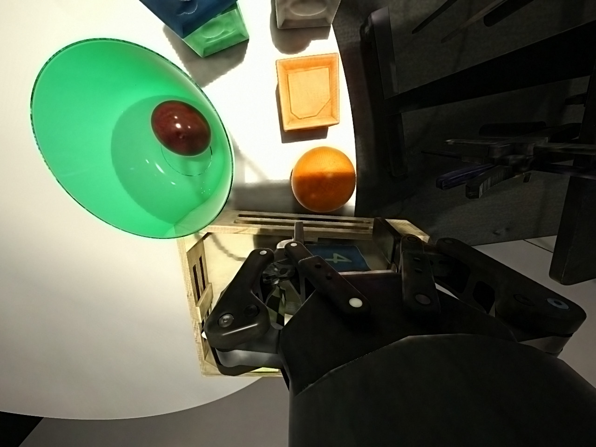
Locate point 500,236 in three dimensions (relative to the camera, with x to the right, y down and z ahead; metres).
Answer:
(1.218, 0.077, 1.193)

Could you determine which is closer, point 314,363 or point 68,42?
point 314,363

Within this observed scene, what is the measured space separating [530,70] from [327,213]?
1.291ft

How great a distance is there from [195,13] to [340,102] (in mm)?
148

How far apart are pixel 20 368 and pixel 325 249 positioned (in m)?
0.632

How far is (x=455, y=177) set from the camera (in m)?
0.294

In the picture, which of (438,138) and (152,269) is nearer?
(152,269)

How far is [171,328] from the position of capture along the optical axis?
358 millimetres

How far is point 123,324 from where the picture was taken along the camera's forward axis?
0.349 m

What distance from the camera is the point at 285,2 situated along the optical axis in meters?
0.165

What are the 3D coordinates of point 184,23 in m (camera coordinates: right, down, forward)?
(-0.085, -0.149, 0.148)

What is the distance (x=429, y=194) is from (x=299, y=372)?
124.2 cm

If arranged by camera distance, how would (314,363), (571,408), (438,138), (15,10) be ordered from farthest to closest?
(438,138) → (15,10) → (314,363) → (571,408)

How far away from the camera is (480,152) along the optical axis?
13.32 inches

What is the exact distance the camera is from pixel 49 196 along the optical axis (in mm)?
255

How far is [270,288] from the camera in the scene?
0.398ft

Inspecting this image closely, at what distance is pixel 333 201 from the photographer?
20.6 centimetres
